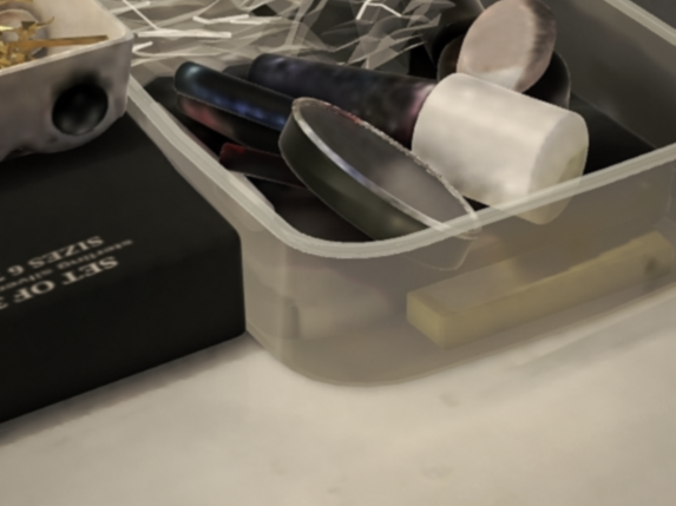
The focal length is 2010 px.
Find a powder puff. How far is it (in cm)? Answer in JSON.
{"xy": [524, 35], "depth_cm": 58.1}
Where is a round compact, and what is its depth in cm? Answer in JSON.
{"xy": [356, 184], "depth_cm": 50.8}
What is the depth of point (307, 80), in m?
0.585
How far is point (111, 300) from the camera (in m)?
0.513
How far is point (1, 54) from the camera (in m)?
0.572
